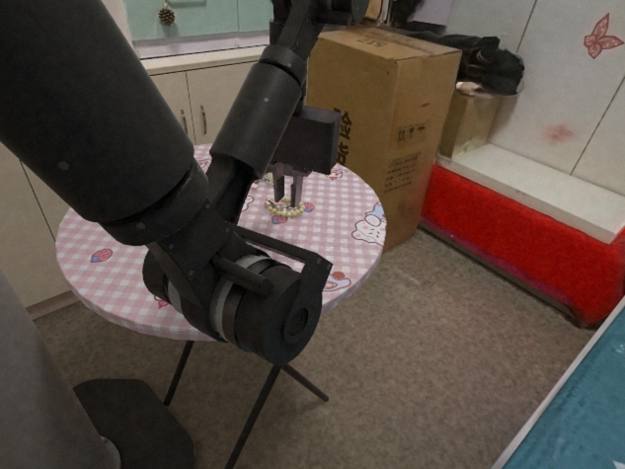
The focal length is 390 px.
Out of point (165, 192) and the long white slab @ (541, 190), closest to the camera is point (165, 192).
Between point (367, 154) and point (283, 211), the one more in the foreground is point (283, 211).
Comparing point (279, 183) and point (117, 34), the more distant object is point (279, 183).
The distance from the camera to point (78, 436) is 81 cm.
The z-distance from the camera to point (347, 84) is 140 cm.
